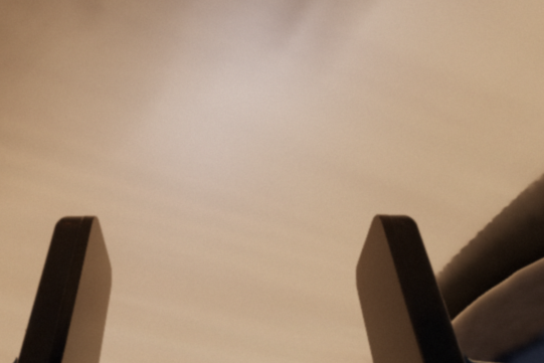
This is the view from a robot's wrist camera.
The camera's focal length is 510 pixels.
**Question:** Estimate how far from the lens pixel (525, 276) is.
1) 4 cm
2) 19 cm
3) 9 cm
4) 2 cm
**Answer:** 2)

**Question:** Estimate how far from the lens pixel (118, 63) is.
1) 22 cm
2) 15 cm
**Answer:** 2)

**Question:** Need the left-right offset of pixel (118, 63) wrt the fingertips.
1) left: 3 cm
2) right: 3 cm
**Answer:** 1)

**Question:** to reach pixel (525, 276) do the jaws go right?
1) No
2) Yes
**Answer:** 2)

